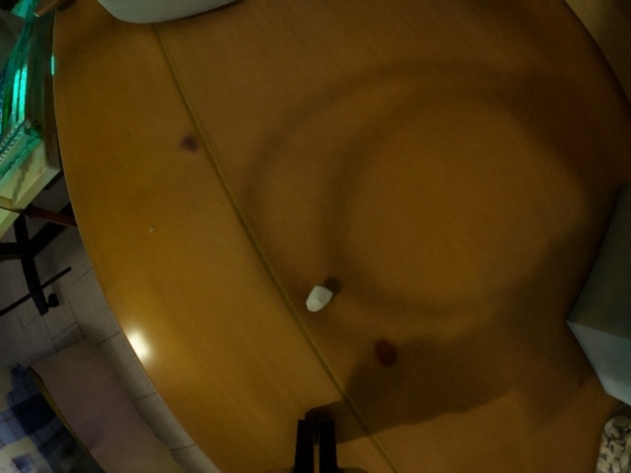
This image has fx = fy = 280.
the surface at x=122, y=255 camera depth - 0.11 meters
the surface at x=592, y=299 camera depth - 0.10 meters
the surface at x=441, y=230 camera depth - 0.11 meters
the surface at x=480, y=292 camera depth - 0.11 meters
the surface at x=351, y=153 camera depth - 0.11 meters
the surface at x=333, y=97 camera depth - 0.11 meters
